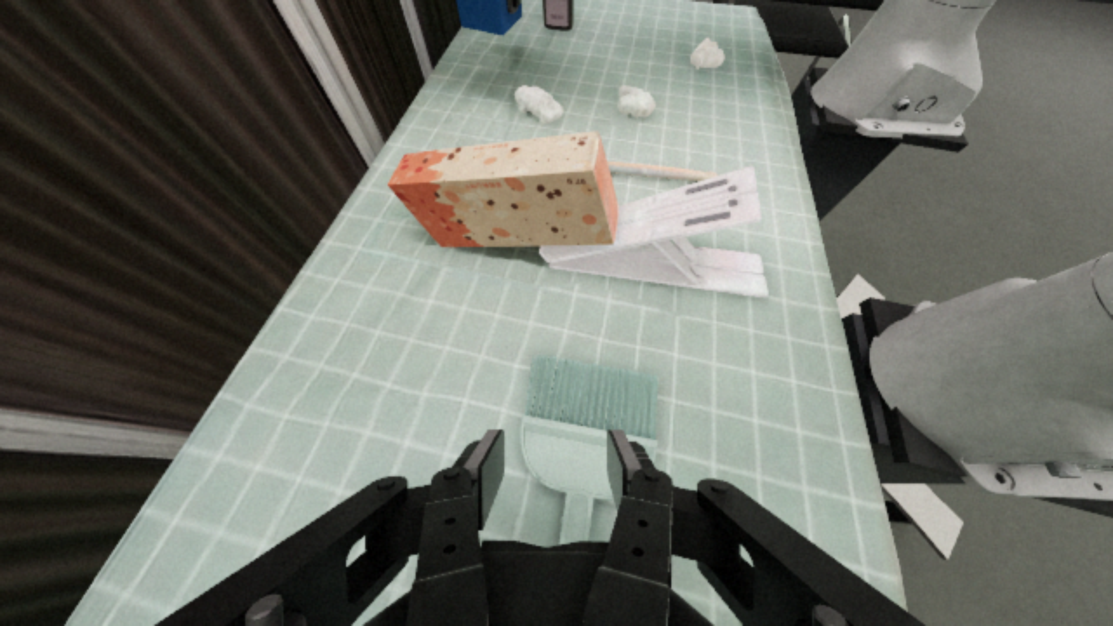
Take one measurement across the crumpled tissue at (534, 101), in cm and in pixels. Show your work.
Actual span ≈ 8.4 cm
Edge pixels: (515, 92), (561, 115)
Span in the image = √((561 − 515)² + (115 − 92)²) = 51 px
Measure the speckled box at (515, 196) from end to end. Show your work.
Actual span ≈ 21.2 cm
Edge pixels: (408, 209), (613, 186)
Span in the image = √((613 − 408)² + (209 − 186)²) = 206 px
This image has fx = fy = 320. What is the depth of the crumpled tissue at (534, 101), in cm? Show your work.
Distance = focal length × actual span ÷ span in the image = 320 × 8.4 ÷ 51 = 52.7 cm
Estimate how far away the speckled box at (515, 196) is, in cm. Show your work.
Distance = focal length × actual span ÷ span in the image = 320 × 21.2 ÷ 206 = 32.9 cm
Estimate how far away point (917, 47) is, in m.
0.43
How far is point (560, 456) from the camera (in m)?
0.28
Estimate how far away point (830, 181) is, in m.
0.60
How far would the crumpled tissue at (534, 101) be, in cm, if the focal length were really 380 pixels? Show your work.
Distance = focal length × actual span ÷ span in the image = 380 × 8.4 ÷ 51 = 62.6 cm
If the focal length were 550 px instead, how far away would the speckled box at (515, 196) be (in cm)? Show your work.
Distance = focal length × actual span ÷ span in the image = 550 × 21.2 ÷ 206 = 56.6 cm
